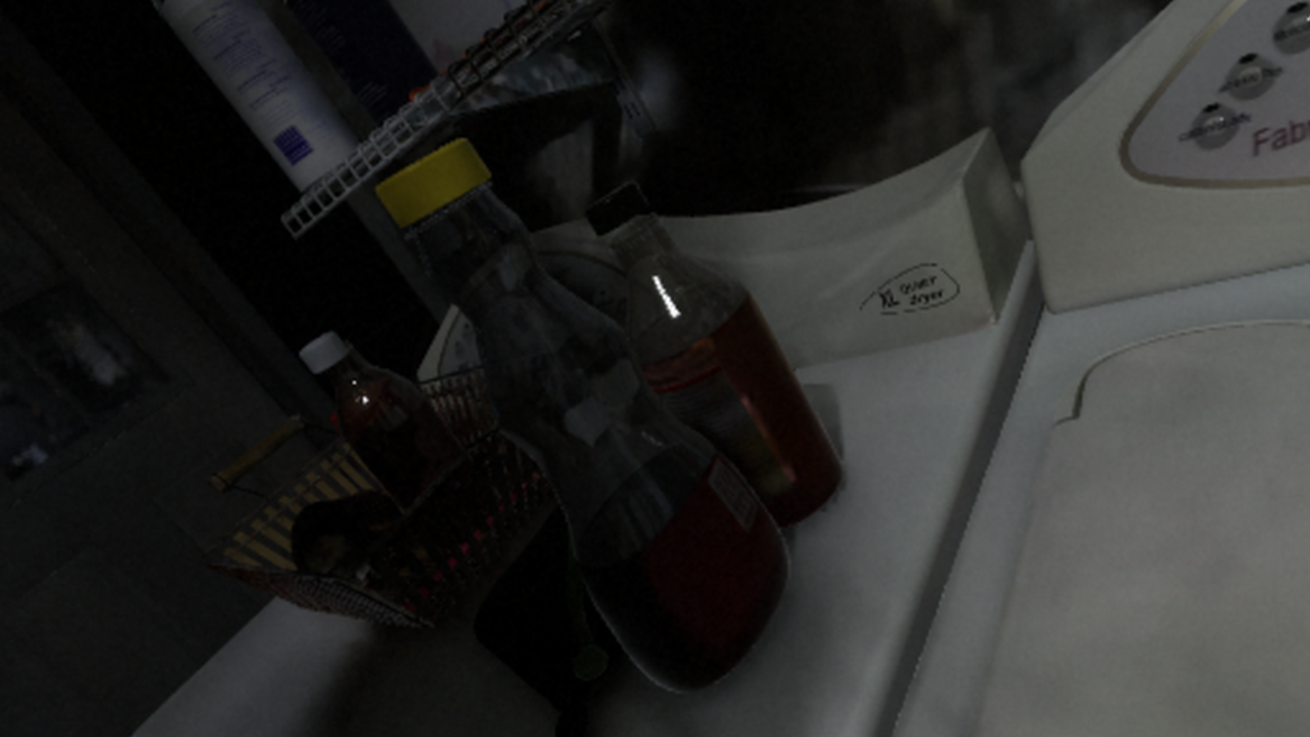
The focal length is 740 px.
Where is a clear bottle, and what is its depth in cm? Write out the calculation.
Location: (630, 513)
Endpoints: (445, 205), (745, 654)
Span in the image = √((745 − 445)² + (654 − 205)²) = 540 px
Physical span ≈ 22.1 cm
Depth = focal length × physical span ÷ span in the image = 740 × 22.1 ÷ 540 = 30.3 cm
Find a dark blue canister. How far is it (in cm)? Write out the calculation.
Location: (385, 67)
Endpoints: (327, 62), (396, 12)
Span in the image = √((396 − 327)² + (62 − 12)²) = 85 px
Physical span ≈ 8.0 cm
Depth = focal length × physical span ÷ span in the image = 740 × 8.0 ÷ 85 = 69.6 cm
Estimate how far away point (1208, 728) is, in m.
0.197
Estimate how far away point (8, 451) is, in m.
1.503
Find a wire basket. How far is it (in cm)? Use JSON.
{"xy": [395, 574], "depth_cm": 46.1}
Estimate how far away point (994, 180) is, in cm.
49.6
